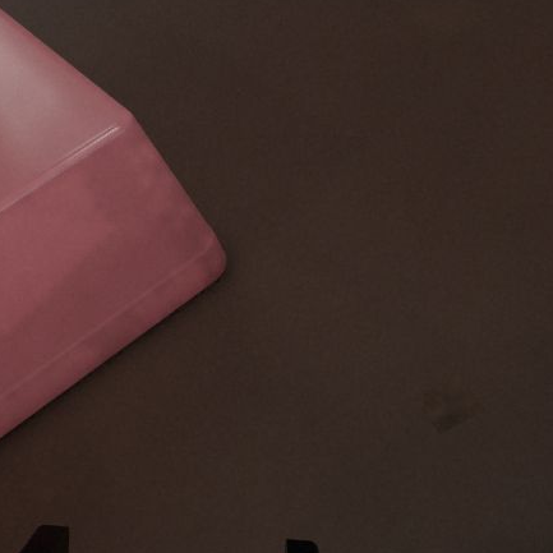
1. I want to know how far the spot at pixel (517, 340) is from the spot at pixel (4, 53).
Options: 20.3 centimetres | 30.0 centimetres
30.0 centimetres
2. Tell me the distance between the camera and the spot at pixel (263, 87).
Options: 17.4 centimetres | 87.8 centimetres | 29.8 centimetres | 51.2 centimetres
51.2 centimetres
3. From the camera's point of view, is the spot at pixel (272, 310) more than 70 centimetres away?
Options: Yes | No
No
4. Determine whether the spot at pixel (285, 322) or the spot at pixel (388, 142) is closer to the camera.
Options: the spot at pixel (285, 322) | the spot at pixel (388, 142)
the spot at pixel (285, 322)
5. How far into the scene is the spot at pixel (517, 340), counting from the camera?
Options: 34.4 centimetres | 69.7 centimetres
34.4 centimetres
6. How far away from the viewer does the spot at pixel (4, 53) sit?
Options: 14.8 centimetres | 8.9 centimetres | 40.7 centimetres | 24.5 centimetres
40.7 centimetres
